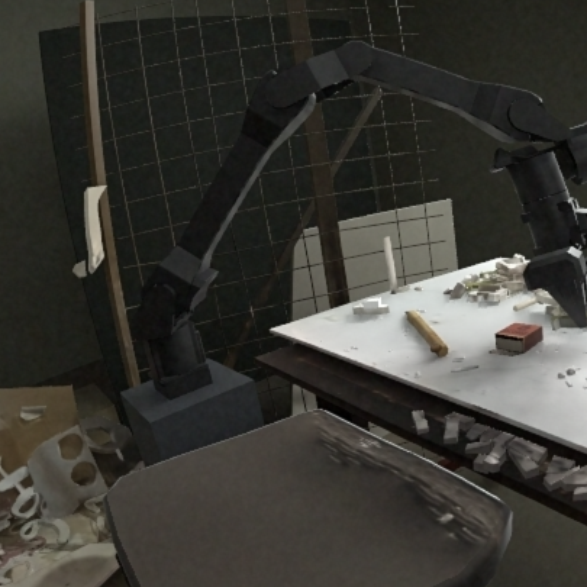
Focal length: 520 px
Question: Which has the larger distance to the camera, point column 157, row 180 or point column 279, row 297?
Answer: Point column 279, row 297.

Question: How far back from the lens is point column 280, row 80?
Answer: 51 cm.

Question: Can you tell how far point column 131, row 157 is from the camera?
Answer: 169 cm.

Question: Find the distance between point column 281, row 189 and the camera.
Answer: 202 cm.

Question: Camera-to-point column 241, row 400 range?
Answer: 63 cm.

Question: Along the viewing direction, how far away is point column 460, row 322?
Answer: 70 cm.

